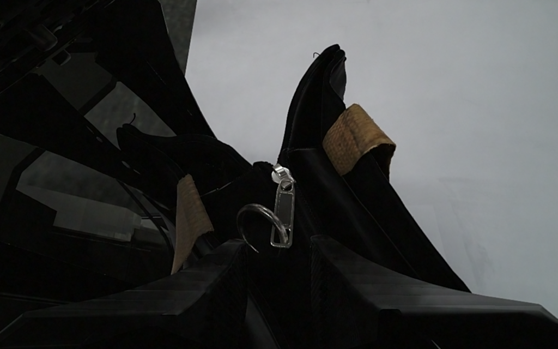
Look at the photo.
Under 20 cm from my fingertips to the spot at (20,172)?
no
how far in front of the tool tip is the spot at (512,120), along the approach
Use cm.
27 cm
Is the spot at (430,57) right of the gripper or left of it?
right
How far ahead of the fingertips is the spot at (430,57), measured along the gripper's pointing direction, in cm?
33 cm
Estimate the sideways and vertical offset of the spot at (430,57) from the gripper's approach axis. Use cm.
right 20 cm and up 13 cm
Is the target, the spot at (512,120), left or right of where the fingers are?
right
